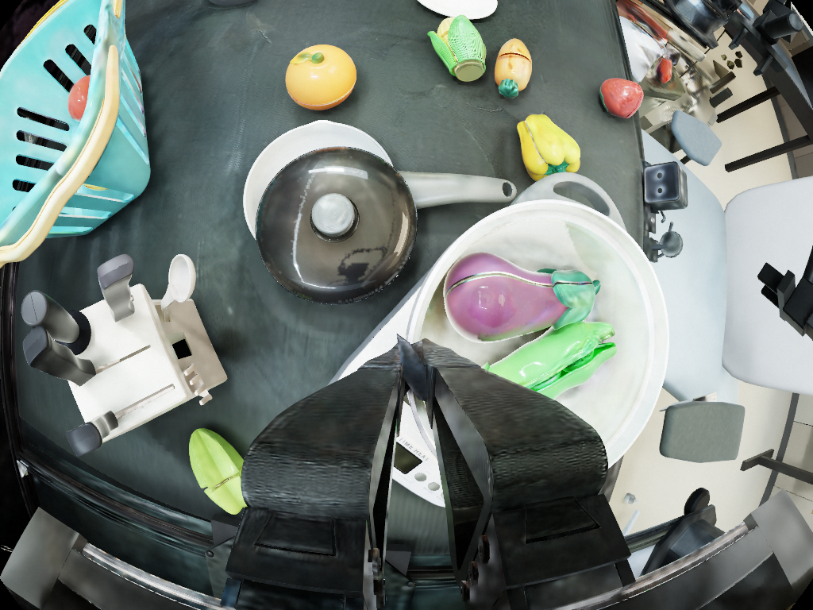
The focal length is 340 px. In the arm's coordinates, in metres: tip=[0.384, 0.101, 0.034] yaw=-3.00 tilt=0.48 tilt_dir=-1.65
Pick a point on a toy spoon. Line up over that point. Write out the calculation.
Toy spoon: pixel (179, 275)
Where the gripper would land: (391, 329)
Offset right in the image ≈ -0.139 m
Offset up in the image ≈ 0.036 m
Image right, in the arm's axes = (cos(yaw), sin(yaw)) = (cos(-3.00), sin(-3.00)) = (-0.990, -0.141)
Image up, in the arm's axes = (-sin(yaw), cos(yaw)) = (0.141, -0.990)
Move = offset right × image right + offset up × image up = -0.139 × (-0.990, -0.141) + 0.036 × (0.141, -0.990) = (0.143, -0.016) m
Goal = tip + move = (0.384, 0.101) + (0.143, -0.016) = (0.527, 0.085) m
Distance to move = √(0.143² + (-0.016)²) = 0.144 m
Lined up to begin with (within 0.02 m)? 0.144 ≥ 0.02, so no
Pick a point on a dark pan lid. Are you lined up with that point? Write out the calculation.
Dark pan lid: pixel (321, 221)
Where the gripper would land: (391, 329)
Offset right in the image ≈ -0.045 m
Offset up in the image ≈ 0.068 m
Image right, in the arm's axes = (cos(yaw), sin(yaw)) = (cos(-3.00), sin(-3.00)) = (-0.990, -0.141)
Image up, in the arm's axes = (-sin(yaw), cos(yaw)) = (0.141, -0.990)
Move = offset right × image right + offset up × image up = -0.045 × (-0.990, -0.141) + 0.068 × (0.141, -0.990) = (0.054, -0.061) m
Goal = tip + move = (0.384, 0.101) + (0.054, -0.061) = (0.438, 0.040) m
Distance to move = √(0.054² + (-0.061)²) = 0.081 m
Lined up (within 0.02 m)? 0.081 ≥ 0.02, so no
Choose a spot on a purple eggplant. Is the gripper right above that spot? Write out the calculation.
Purple eggplant: pixel (486, 312)
Where the gripper would land: (391, 329)
Offset right in the image ≈ 0.029 m
Offset up in the image ≈ 0.014 m
Image right, in the arm's axes = (cos(yaw), sin(yaw)) = (cos(-3.00), sin(-3.00)) = (-0.990, -0.141)
Image up, in the arm's axes = (-sin(yaw), cos(yaw)) = (0.141, -0.990)
Move = offset right × image right + offset up × image up = 0.029 × (-0.990, -0.141) + 0.014 × (0.141, -0.990) = (-0.027, -0.018) m
Goal = tip + move = (0.384, 0.101) + (-0.027, -0.018) = (0.357, 0.083) m
Distance to move = √((-0.027)² + (-0.018)²) = 0.032 m
Lined up (within 0.02 m)? 0.032 ≥ 0.02, so no
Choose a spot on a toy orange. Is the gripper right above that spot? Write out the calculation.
Toy orange: pixel (316, 85)
Where the gripper would land: (391, 329)
Offset right in the image ≈ -0.059 m
Offset up in the image ≈ 0.183 m
Image right, in the arm's axes = (cos(yaw), sin(yaw)) = (cos(-3.00), sin(-3.00)) = (-0.990, -0.141)
Image up, in the arm's axes = (-sin(yaw), cos(yaw)) = (0.141, -0.990)
Move = offset right × image right + offset up × image up = -0.059 × (-0.990, -0.141) + 0.183 × (0.141, -0.990) = (0.084, -0.173) m
Goal = tip + move = (0.384, 0.101) + (0.084, -0.173) = (0.468, -0.072) m
Distance to move = √(0.084² + (-0.173)²) = 0.192 m
Lined up (within 0.02 m)? 0.192 ≥ 0.02, so no
